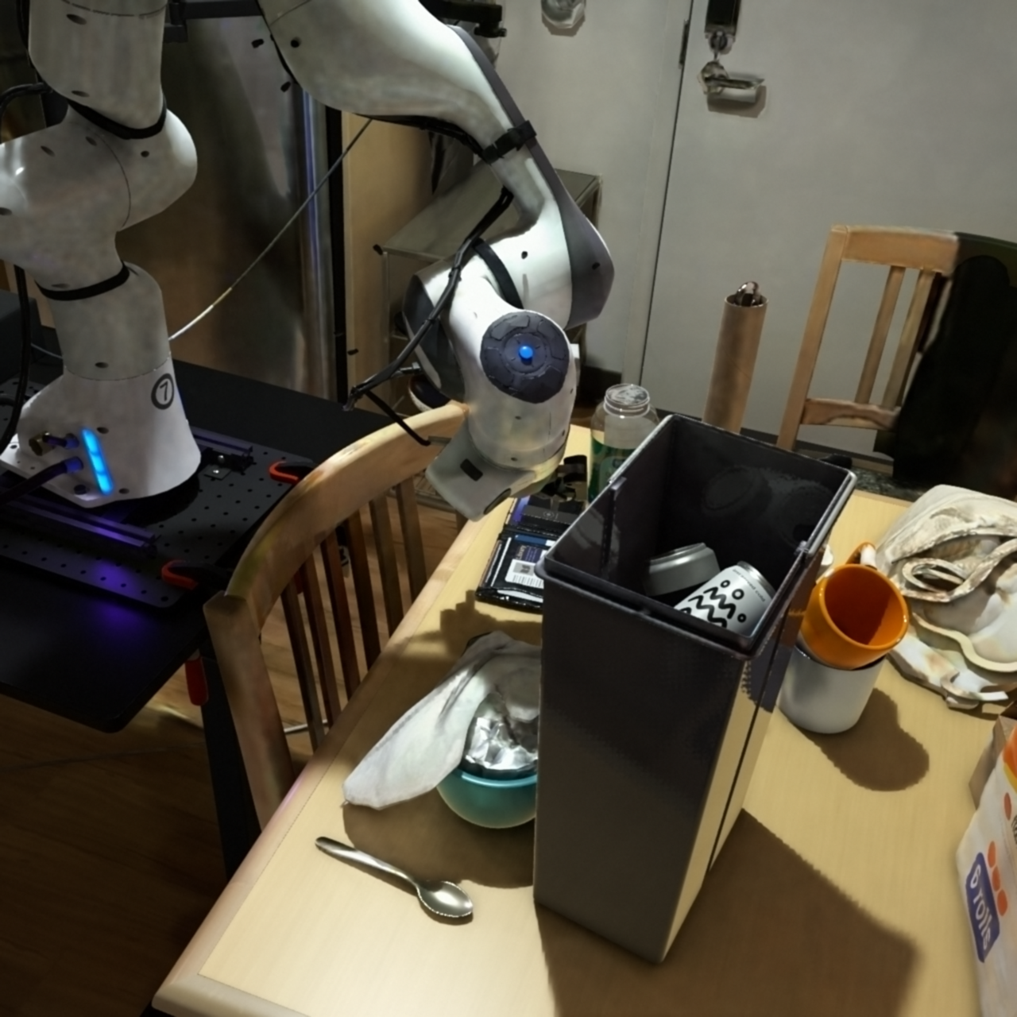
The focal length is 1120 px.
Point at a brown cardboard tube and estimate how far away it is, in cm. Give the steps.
Location: (734, 390)
Edge pixels: (714, 357), (754, 365)
Span in pixels = sqrt((754 - 714)**2 + (365 - 357)**2) = 41 px
Physical span ~ 4.4 cm
Depth = focal length * physical span / span in pixels = 1120 * 4.4 / 41 = 120.2 cm
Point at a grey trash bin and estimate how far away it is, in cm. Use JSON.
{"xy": [612, 656], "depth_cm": 71.6}
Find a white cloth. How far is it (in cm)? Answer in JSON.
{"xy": [402, 762], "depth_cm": 91.6}
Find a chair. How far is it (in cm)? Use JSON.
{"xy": [353, 475], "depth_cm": 124.1}
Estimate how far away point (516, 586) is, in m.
1.212
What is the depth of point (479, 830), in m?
0.969
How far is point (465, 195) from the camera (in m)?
2.556
